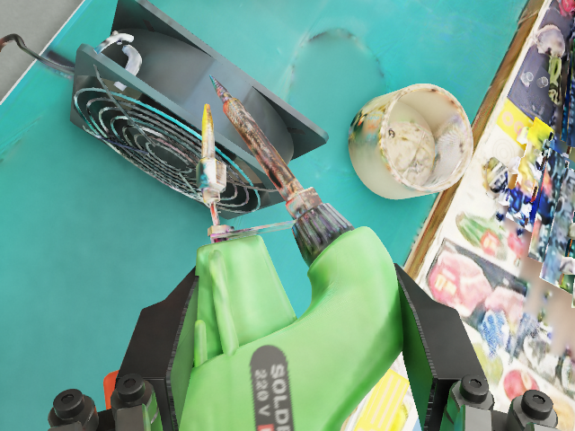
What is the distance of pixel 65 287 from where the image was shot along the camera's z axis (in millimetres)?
320

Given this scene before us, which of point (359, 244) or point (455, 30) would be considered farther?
point (455, 30)

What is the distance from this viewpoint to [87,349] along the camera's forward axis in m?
0.322

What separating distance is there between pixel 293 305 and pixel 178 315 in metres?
0.240

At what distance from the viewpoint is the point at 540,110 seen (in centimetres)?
46.7

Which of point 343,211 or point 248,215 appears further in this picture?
point 343,211

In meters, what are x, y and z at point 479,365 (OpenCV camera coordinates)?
(0.048, 0.037, 0.130)

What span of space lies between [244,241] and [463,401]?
83mm

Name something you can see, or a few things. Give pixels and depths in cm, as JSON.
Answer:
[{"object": "round container", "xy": [426, 141], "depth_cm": 43.3}, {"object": "green soldering gun", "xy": [352, 271], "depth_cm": 15.9}]

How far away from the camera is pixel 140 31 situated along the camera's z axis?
25.2 cm

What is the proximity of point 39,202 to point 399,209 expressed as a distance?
0.873 feet

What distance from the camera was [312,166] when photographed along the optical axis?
39.6 centimetres

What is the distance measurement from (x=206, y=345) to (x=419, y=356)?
0.064 m

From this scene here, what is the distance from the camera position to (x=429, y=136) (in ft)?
1.424

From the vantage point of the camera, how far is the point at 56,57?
33.0 cm

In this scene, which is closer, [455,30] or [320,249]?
[320,249]

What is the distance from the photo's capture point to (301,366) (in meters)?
0.154

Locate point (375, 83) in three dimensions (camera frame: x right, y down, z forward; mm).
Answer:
(73, -108, 426)
